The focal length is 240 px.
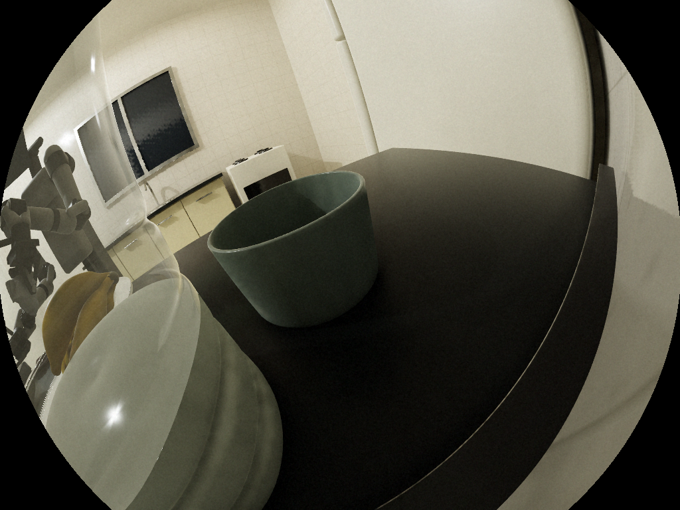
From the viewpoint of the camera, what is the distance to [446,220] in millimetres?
179

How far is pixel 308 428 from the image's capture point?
0.263 ft

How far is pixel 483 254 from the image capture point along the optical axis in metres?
0.13

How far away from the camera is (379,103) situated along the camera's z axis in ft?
1.95

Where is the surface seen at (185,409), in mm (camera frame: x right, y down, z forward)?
(-34, 34, 36)

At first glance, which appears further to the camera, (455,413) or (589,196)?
(589,196)

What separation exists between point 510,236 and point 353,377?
0.469 feet

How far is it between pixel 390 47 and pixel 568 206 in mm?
571

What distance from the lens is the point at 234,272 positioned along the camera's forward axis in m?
0.11

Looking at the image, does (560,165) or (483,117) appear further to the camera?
(483,117)

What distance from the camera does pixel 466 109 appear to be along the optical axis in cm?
38.8

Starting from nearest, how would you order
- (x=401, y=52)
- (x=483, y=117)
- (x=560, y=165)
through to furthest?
(x=560, y=165), (x=483, y=117), (x=401, y=52)

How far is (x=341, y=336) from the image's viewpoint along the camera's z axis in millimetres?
119

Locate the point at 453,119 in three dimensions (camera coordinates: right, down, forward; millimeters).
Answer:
(257, -309, 432)

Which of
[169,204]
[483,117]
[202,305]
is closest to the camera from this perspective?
[202,305]

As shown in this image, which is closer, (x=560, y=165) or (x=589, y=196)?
(x=589, y=196)

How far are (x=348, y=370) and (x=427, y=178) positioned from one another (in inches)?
9.60

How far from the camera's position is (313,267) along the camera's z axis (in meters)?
0.10

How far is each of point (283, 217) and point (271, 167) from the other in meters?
1.89

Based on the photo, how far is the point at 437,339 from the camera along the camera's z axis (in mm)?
100

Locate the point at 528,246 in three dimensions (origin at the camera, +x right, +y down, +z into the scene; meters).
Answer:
(0.129, -0.006, 0.125)

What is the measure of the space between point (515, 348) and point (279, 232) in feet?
0.58

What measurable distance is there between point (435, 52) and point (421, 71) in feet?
0.23
